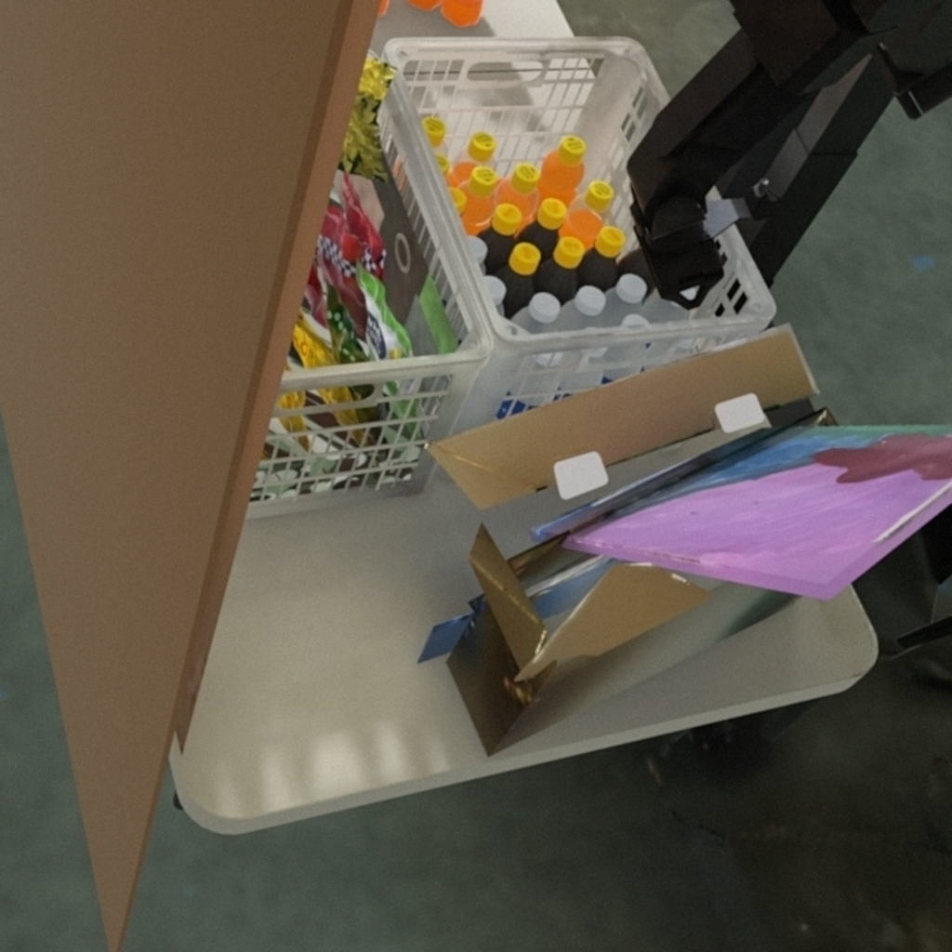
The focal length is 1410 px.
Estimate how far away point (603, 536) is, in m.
1.212
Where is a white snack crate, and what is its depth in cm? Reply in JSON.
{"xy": [458, 387], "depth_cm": 129.9}
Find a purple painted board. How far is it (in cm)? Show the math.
Location: (789, 484)
Edge pixels: (608, 516), (939, 511)
Size in pixels = √((939 − 608)² + (516 − 511)²) = 331 px
Physical size ≈ 29.0 cm
Distance = focal length × physical size ÷ size in pixels = 1410 × 29.0 ÷ 331 = 123.5 cm
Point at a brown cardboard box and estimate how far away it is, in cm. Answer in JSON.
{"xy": [561, 676], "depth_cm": 120.1}
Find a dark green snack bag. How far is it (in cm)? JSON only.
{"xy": [352, 350], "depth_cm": 129.1}
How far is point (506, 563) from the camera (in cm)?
117.7
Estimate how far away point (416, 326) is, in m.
1.422
